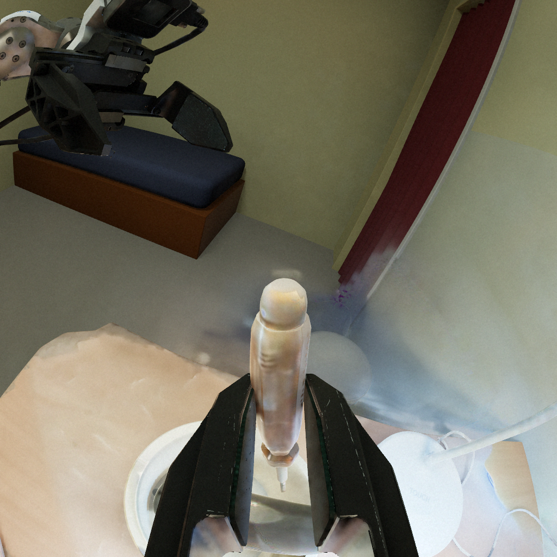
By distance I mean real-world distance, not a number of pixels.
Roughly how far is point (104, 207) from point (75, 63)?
5.519ft

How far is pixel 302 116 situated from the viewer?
5.548ft

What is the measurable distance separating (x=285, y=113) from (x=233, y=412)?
2008 mm

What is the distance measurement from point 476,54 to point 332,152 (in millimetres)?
1184

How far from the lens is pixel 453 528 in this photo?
0.136m

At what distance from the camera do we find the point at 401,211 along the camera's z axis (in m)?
1.219

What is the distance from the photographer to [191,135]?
16.2 centimetres

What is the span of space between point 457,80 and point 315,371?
4.481 ft

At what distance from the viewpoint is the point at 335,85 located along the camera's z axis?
5.030ft

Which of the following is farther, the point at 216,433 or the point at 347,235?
the point at 347,235

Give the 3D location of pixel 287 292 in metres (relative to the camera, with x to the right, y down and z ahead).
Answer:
(0.002, 0.003, 0.062)

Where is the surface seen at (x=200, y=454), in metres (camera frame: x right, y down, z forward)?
(-0.015, 0.034, 0.046)

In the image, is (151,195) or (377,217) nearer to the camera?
(151,195)

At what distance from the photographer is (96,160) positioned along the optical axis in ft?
4.244

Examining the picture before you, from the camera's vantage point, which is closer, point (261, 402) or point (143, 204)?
point (261, 402)

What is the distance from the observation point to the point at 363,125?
1.656 m

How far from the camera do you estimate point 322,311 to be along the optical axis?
1.091 m
